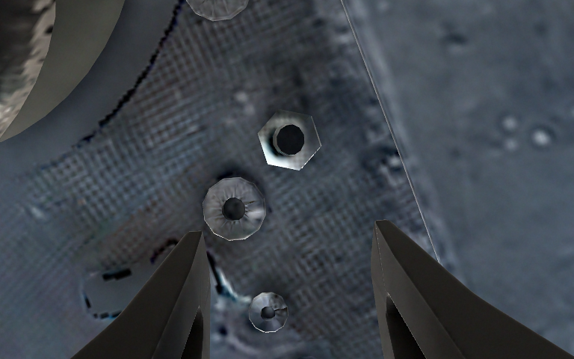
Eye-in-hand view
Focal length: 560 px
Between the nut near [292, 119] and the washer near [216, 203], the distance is 3.4 cm.
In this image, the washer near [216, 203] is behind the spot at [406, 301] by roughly 7.7 cm.
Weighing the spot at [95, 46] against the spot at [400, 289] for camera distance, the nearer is the spot at [400, 289].
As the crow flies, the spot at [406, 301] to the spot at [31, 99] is 11.7 cm.
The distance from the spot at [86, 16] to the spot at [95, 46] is 1.4 cm.
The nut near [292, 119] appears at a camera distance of 15.3 cm.
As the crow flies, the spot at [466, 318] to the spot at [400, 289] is 1.9 cm.
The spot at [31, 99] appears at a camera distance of 15.2 cm.
